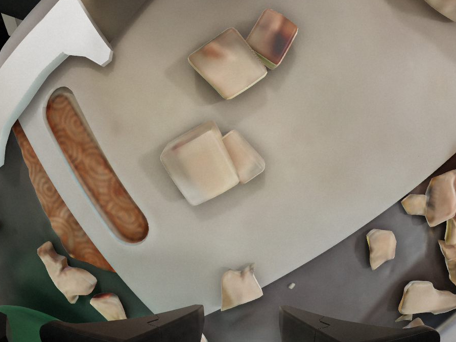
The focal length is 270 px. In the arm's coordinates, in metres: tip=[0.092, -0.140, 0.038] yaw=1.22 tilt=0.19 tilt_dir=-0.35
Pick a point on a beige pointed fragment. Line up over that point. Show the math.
Beige pointed fragment: at (248, 291)
Spot straight below the gripper: (242, 287)
Offset right in the image ≈ 0.003 m
Offset up in the image ≈ -0.003 m
Image right, in the arm's axes = (cos(yaw), sin(yaw)) = (cos(1.22), sin(1.22)) = (0.344, 0.939)
Image up, in the arm's axes = (-sin(yaw), cos(yaw)) = (-0.939, 0.344)
Move = offset right × image right + offset up × image up = 0.003 × (0.344, 0.939) + (-0.003) × (-0.939, 0.344) = (0.004, 0.002) m
Target = tip + move = (0.092, -0.140) + (0.004, 0.002) = (0.096, -0.138) m
Distance to move = √(0.004² + 0.002²) = 0.004 m
Already lined up (within 0.02 m)? 0.004 < 0.02, so yes
